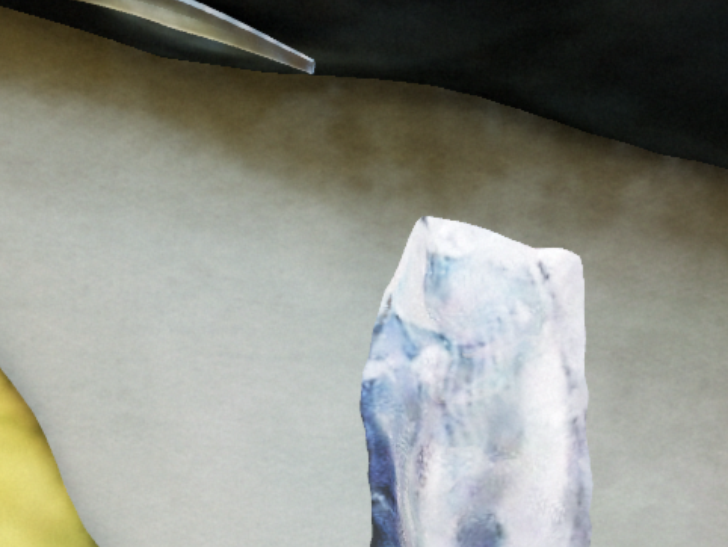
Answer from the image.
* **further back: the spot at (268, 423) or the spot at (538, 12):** The spot at (268, 423)
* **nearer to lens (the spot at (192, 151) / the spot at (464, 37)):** The spot at (464, 37)
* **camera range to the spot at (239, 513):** 22.9 cm
